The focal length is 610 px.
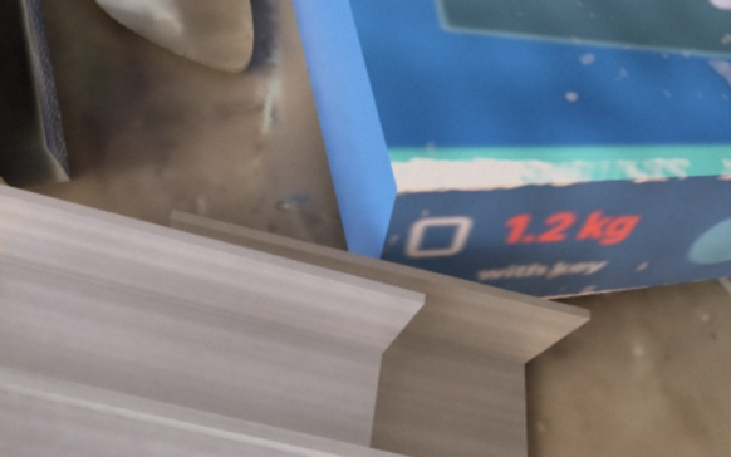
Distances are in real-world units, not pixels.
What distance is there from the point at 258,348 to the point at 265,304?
1.3 centimetres

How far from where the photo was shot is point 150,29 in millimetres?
184

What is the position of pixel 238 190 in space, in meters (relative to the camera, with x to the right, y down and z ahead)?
(-0.035, -0.011, 0.169)

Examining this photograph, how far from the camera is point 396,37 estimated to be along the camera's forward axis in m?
0.142

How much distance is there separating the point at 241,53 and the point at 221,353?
0.318 ft

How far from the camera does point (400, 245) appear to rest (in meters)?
0.136

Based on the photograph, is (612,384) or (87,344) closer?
(87,344)

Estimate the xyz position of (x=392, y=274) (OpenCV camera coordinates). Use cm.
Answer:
(0.6, 1.0, 13.0)

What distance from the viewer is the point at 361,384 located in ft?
0.476

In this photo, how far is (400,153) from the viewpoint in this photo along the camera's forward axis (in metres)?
0.125

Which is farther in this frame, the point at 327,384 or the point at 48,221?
the point at 327,384

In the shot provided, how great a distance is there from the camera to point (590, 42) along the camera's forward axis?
156 millimetres

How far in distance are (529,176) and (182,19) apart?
0.122m

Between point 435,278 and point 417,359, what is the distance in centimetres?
3.2

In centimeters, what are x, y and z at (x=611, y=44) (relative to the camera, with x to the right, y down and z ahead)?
(6.3, -4.7, 15.7)

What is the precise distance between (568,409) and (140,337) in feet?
0.354

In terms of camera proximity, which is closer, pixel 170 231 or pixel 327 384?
pixel 170 231

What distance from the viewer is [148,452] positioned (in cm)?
12.4

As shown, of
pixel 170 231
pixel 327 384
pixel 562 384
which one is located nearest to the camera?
pixel 170 231

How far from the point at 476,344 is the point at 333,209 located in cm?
5.4

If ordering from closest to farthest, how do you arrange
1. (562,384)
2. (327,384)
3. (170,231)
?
(170,231) < (327,384) < (562,384)

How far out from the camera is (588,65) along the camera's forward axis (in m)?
0.151

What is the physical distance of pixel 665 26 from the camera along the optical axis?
16.5 cm
